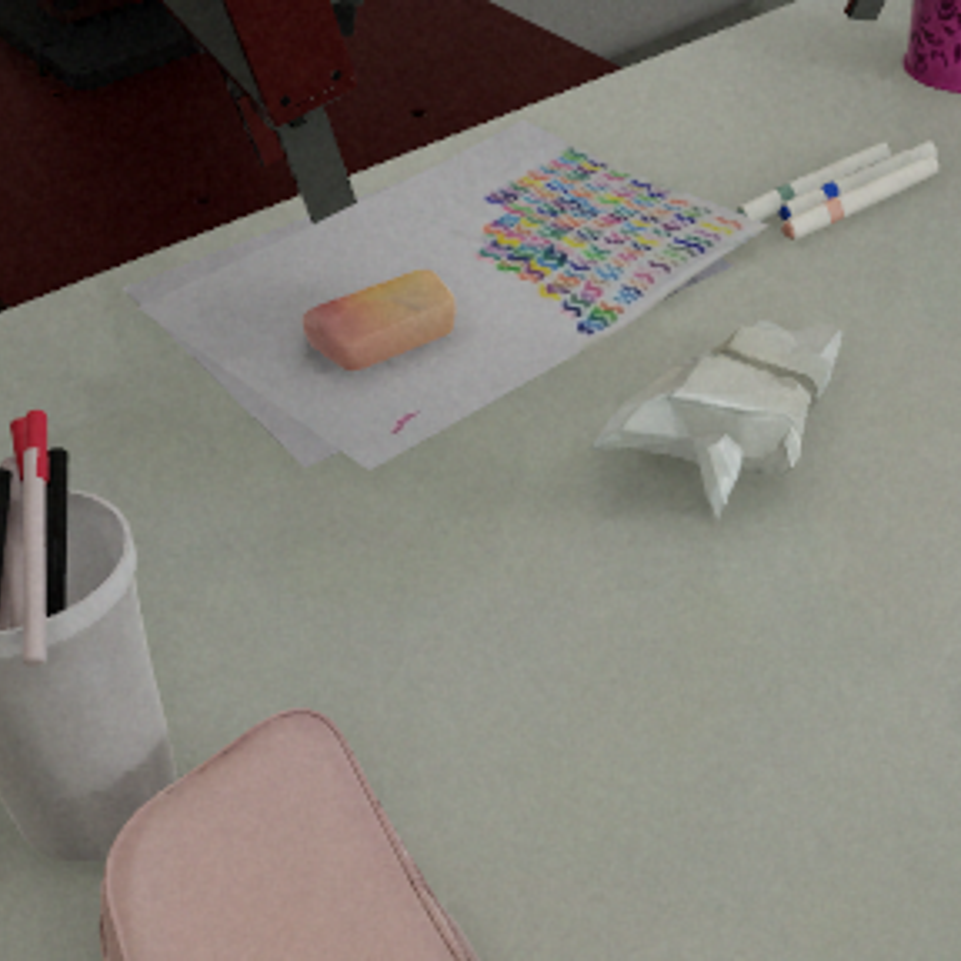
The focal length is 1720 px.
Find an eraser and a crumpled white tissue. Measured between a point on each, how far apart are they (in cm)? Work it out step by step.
Eraser: pixel (428, 311), depth ≈ 93.8 cm
Crumpled white tissue: pixel (749, 418), depth ≈ 80.2 cm
Gap in the image plane ≈ 17.5 cm
Depth gap = 93.8 - 80.2 = 13.6 cm
Total distance = √(gap in the image plane² + depth gap²) = √(17.5² + 13.6²) = 22.2 cm
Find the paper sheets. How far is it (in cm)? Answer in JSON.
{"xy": [585, 261], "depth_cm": 100.9}
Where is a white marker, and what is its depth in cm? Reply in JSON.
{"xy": [835, 215], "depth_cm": 103.9}
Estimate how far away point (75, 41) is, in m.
1.435
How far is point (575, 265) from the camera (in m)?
1.007
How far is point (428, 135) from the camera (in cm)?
133.3
